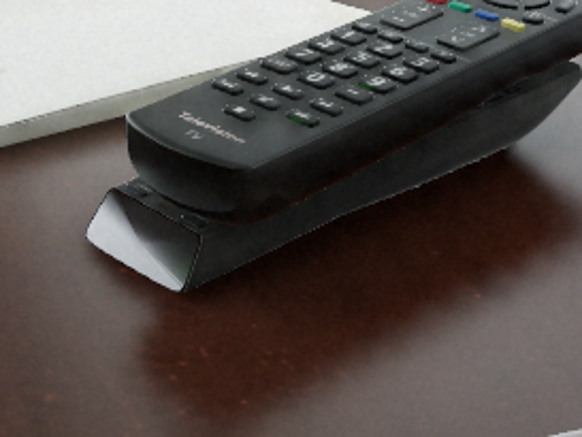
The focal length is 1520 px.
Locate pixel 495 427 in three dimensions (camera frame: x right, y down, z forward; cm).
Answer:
(4.9, 5.0, 36.3)

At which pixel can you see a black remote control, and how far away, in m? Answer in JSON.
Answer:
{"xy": [310, 124], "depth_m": 0.420}

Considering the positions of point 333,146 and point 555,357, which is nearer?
point 555,357

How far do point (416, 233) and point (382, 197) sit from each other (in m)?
0.02

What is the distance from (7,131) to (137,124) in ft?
0.33

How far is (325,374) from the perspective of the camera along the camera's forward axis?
15.10 inches

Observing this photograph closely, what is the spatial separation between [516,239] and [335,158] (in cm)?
6.7

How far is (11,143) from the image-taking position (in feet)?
1.67

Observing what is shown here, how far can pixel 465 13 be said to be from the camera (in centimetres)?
49.8

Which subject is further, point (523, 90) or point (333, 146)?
point (523, 90)

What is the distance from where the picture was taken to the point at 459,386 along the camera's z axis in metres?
0.38

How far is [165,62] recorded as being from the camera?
56.0 cm

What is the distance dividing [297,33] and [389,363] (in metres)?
0.23

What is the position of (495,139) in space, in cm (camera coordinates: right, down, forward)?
(6.7, -2.6, 49.3)

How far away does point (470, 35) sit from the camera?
47.8cm

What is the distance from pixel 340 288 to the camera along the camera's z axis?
42.4 centimetres

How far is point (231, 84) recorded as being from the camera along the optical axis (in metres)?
0.44
